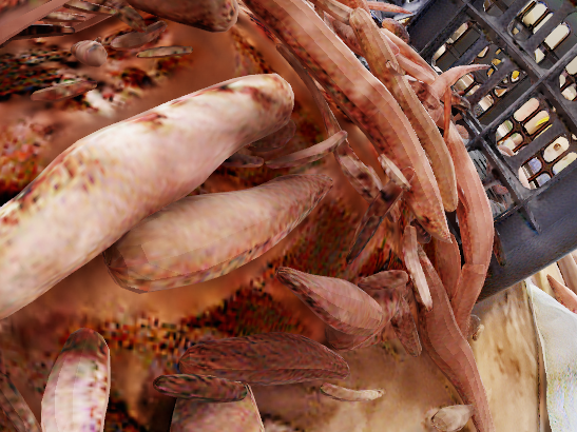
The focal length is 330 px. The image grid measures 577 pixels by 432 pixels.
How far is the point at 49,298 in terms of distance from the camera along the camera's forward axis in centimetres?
6.7

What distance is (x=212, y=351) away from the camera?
9.2 cm

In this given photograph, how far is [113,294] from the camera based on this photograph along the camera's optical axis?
76 mm

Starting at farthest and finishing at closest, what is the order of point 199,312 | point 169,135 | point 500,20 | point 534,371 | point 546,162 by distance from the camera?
point 546,162 > point 534,371 > point 500,20 > point 199,312 > point 169,135

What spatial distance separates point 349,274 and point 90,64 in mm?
121

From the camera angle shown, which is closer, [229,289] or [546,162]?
[229,289]

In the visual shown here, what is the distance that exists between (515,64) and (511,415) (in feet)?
0.815

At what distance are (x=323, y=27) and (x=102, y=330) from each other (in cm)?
11.4

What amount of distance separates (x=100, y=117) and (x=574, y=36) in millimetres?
553

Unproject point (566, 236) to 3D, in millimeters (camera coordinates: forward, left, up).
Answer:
(138, -156, -12)

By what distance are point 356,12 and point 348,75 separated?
3.5cm

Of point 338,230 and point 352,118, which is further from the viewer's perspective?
point 338,230

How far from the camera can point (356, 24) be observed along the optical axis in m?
0.111

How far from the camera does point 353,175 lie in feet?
0.367

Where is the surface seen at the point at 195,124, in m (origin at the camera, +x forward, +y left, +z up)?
(0.067, 0.020, 0.020)

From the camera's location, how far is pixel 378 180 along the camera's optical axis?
11.3 cm

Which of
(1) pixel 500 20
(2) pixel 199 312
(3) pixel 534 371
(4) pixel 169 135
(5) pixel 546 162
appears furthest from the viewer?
(5) pixel 546 162

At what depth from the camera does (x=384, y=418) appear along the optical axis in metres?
0.133

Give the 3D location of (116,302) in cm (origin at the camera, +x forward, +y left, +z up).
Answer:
(7.7, 4.5, -2.3)

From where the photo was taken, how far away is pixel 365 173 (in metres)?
0.112

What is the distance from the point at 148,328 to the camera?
0.082 m

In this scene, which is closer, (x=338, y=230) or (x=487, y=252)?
(x=338, y=230)

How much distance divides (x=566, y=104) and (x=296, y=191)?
17.3 cm
